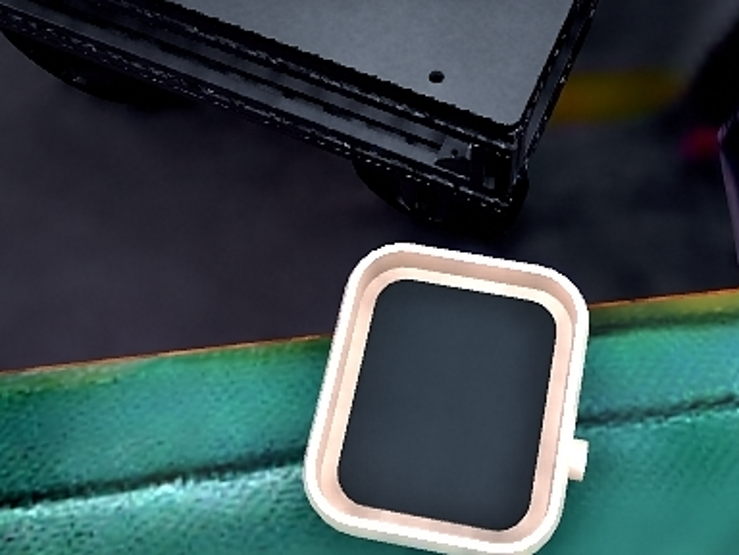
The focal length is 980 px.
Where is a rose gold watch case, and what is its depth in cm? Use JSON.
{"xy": [422, 334], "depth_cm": 15.3}
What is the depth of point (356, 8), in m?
0.642
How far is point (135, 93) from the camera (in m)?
1.012
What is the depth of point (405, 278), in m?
0.158
